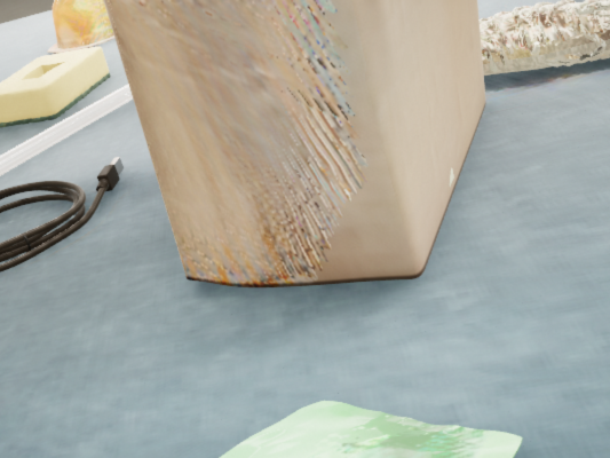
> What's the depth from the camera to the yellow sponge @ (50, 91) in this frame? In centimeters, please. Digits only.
89.9
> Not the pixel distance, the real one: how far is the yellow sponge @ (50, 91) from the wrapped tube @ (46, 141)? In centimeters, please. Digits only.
9.2
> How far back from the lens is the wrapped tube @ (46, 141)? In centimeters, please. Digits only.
82.1
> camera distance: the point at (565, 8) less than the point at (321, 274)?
no
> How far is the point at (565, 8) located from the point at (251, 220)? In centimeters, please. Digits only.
29.9
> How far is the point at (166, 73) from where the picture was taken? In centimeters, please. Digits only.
48.3
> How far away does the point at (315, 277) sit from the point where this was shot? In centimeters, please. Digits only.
51.2
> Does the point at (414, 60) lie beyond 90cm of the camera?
no
